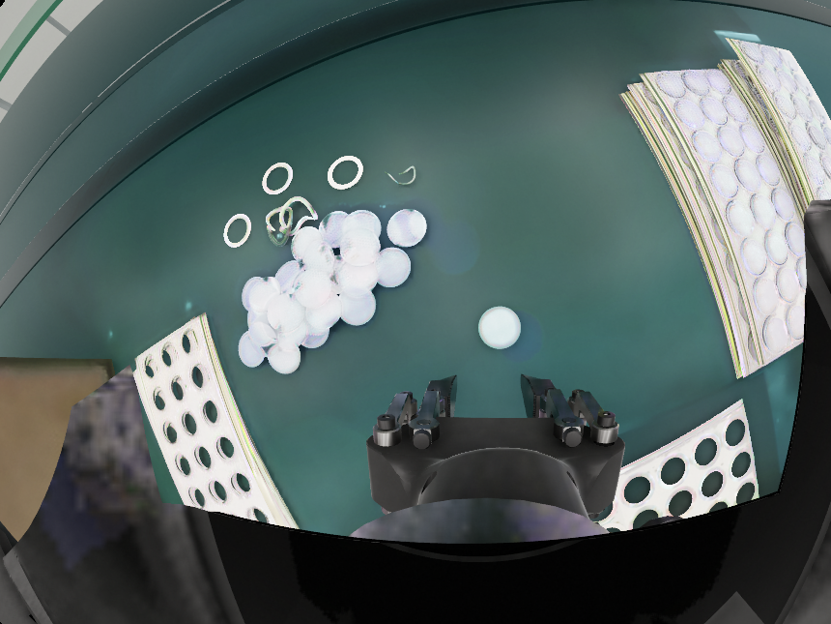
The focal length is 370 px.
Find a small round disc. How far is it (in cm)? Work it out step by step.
Position in the image: (500, 324)
Edges: (499, 306), (499, 349)
Span in pixels = 349 - 306 = 43 px
True span ≈ 3.2 cm
Distance = focal length × true span / span in pixels = 370 × 3.2 / 43 = 27.5 cm
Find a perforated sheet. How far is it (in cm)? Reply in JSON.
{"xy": [282, 511], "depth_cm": 27.9}
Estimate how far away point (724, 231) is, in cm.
24.9
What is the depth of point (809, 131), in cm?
21.9
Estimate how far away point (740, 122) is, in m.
0.255
